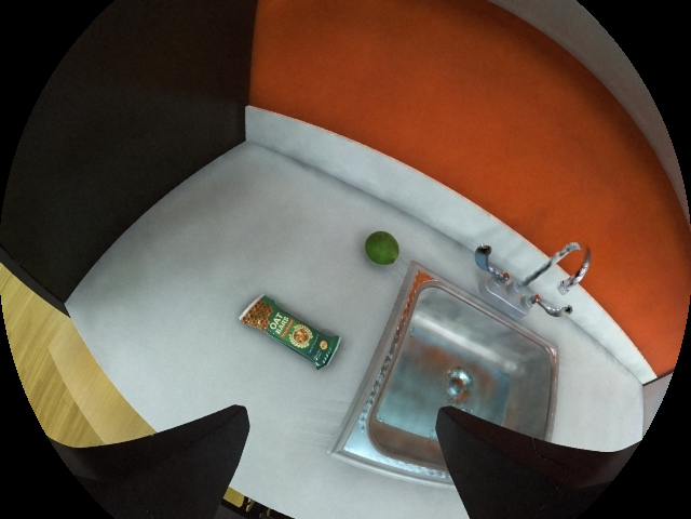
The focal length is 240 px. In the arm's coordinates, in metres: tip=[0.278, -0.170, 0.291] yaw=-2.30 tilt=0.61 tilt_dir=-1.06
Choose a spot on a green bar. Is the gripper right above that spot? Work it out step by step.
Green bar: pixel (294, 329)
Where the gripper would land: (302, 407)
Error right in the image ≈ -0.018 m
Error up in the image ≈ 0.104 m
Image right, in the arm's axes = (cos(yaw), sin(yaw)) = (cos(-2.30), sin(-2.30)) = (-0.666, -0.746)
Image up, in the arm's axes = (-sin(yaw), cos(yaw)) = (0.746, -0.666)
Move = error right × image right + error up × image up = -0.018 × (-0.666, -0.746) + 0.104 × (0.746, -0.666) = (0.090, -0.056) m
Goal = tip + move = (0.278, -0.170) + (0.090, -0.056) = (0.368, -0.226) m
Length of the move = √(0.090² + (-0.056)²) = 0.106 m
Lined up (within 0.02 m)? 0.106 ≥ 0.02, so no
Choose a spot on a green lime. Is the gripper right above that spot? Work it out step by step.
Green lime: pixel (385, 251)
Where the gripper would land: (302, 407)
Error right in the image ≈ 0.115 m
Error up in the image ≈ 0.236 m
Image right, in the arm's axes = (cos(yaw), sin(yaw)) = (cos(-2.30), sin(-2.30)) = (-0.666, -0.746)
Image up, in the arm's axes = (-sin(yaw), cos(yaw)) = (0.746, -0.666)
Move = error right × image right + error up × image up = 0.115 × (-0.666, -0.746) + 0.236 × (0.746, -0.666) = (0.099, -0.243) m
Goal = tip + move = (0.278, -0.170) + (0.099, -0.243) = (0.377, -0.413) m
Length of the move = √(0.099² + (-0.243)²) = 0.262 m
Lined up (within 0.02 m)? 0.262 ≥ 0.02, so no
